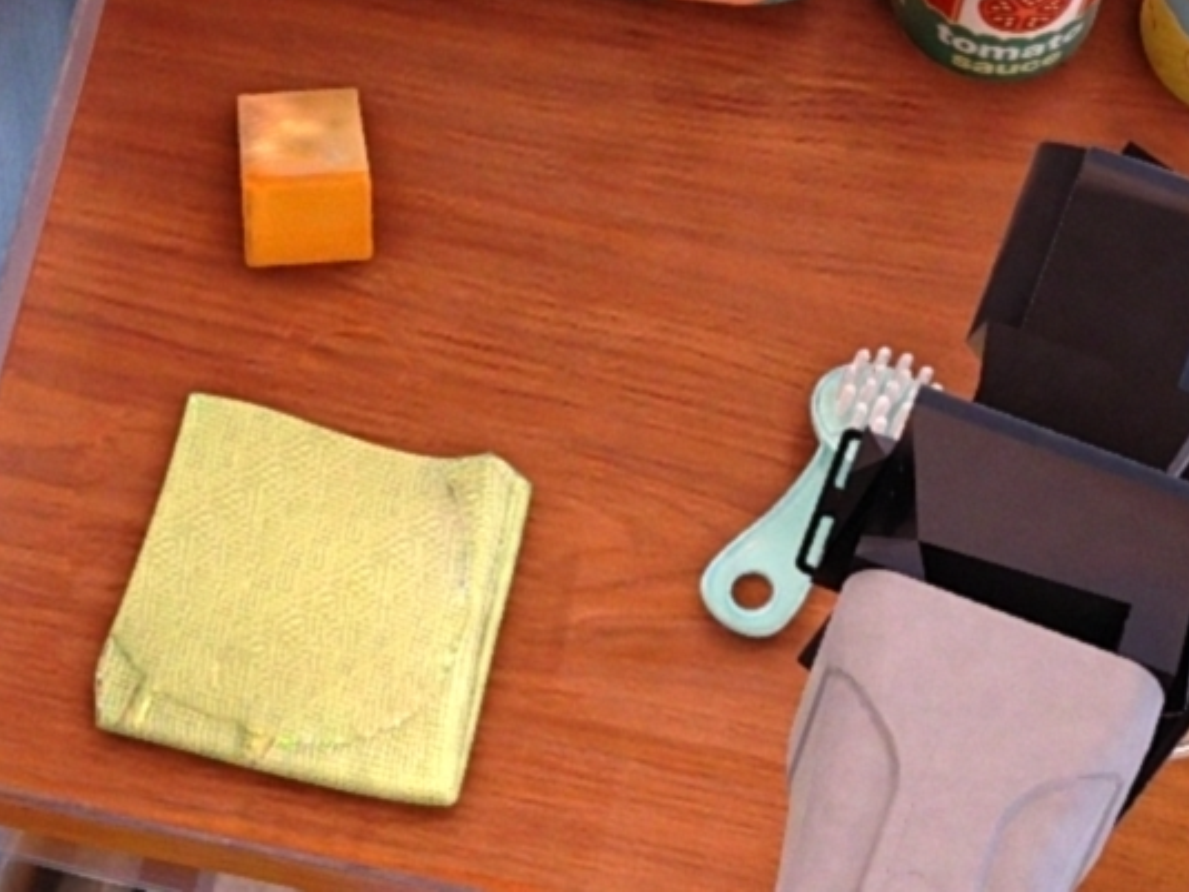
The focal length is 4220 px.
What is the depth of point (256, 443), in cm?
124.6
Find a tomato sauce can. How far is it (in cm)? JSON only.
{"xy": [990, 36], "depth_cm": 127.8}
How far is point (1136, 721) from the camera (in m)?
0.810
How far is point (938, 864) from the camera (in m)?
0.780
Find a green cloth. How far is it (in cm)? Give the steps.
Location: (367, 628)
Endpoints: (140, 554), (495, 640)
Apparent size = sqrt((495 - 140)^2 + (640 - 554)^2) = 365 px
Real size: about 10.6 cm
Depth = focal length * real size / apparent size = 4220 * 10.6 / 365 = 122.6 cm
